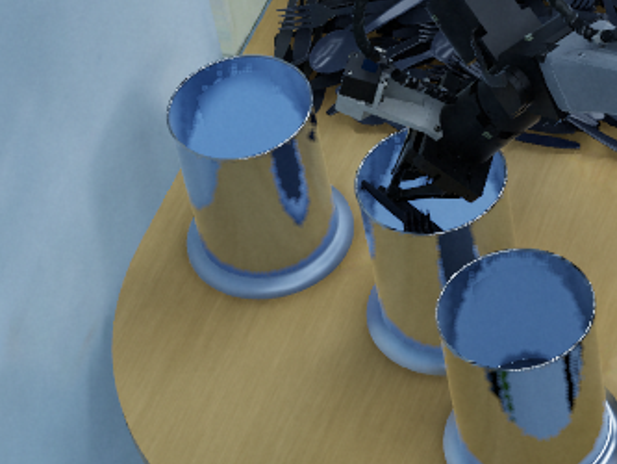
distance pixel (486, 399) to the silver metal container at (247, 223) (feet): 1.1
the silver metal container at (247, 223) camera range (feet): 8.2
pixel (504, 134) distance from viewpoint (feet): 7.6
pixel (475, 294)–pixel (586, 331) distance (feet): 0.4
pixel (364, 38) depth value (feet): 7.4
